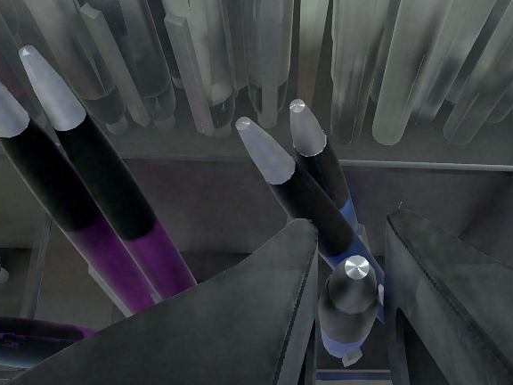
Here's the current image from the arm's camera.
In the end effector's frame, what displacement reaches the purple black pen seen at <163, 256>?
A. left 2 in, down 2 in, forward 2 in
B. right 2 in, up 2 in, forward 2 in
C. left 2 in, up 2 in, forward 2 in
D. right 2 in, down 2 in, forward 2 in
A. left 2 in, down 2 in, forward 2 in
